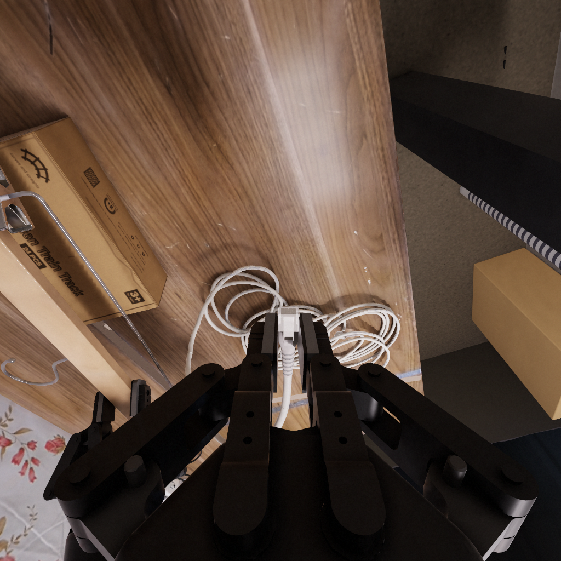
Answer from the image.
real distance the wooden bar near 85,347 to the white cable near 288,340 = 0.219 metres.
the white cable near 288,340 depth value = 0.160 metres.
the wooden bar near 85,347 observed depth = 0.281 metres.
